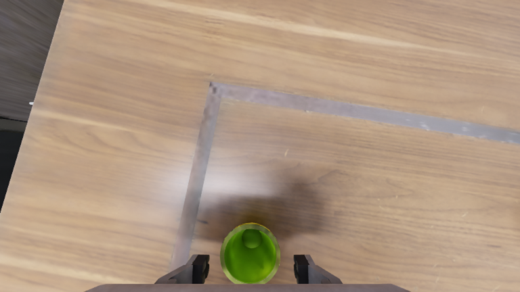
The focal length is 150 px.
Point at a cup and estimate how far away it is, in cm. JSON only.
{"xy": [241, 251], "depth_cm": 16.7}
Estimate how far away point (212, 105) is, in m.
0.19
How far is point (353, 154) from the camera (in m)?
0.19
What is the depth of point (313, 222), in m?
0.18
